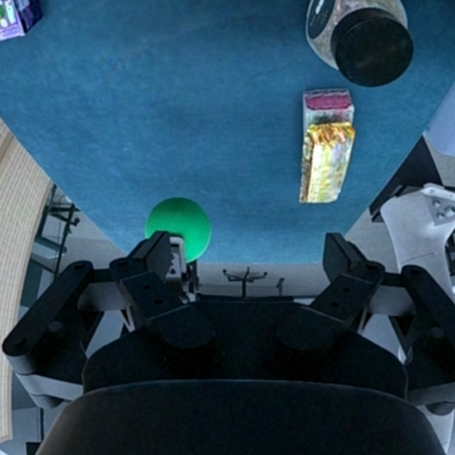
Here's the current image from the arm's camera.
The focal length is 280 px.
In this wrist-cam shot, is the green ball on the left or the right side of the fingers?
1) right
2) left
2
Gripper needs to go left or right to reach the gold wrapped snack pack?
1) right
2) left
1
What is the depth value of the purple box at pixel (x=18, y=8)?
1) 3.8 cm
2) 16.1 cm
3) 7.8 cm
4) 33.2 cm
2
The purple box at pixel (x=18, y=8) — how much sideways and how much up or down to line up?
1) 22.5 cm to the left and 20.4 cm down
2) 22.5 cm to the left and 20.4 cm up
3) 22.5 cm to the right and 20.4 cm up
4) 22.5 cm to the right and 20.4 cm down
2
can u tell if point (x=141, y=180) is left or right of gripper
1) left
2) right
1
How far should the end effector advance along its axis to be level with the gold wrapped snack pack?
1) 31.3 cm
2) 19.8 cm
3) 12.5 cm
4) 7.9 cm
2
how much do we translate the arm in the plane at right angles to the fingers to target point (x=322, y=78)
1) 9.1 cm to the left and 12.8 cm down
2) 9.1 cm to the right and 12.8 cm up
3) 9.1 cm to the right and 12.8 cm down
4) 9.1 cm to the left and 12.8 cm up
2
To point my fingers straight at the gold wrapped snack pack, up or down in my image?
1) up
2) down
1
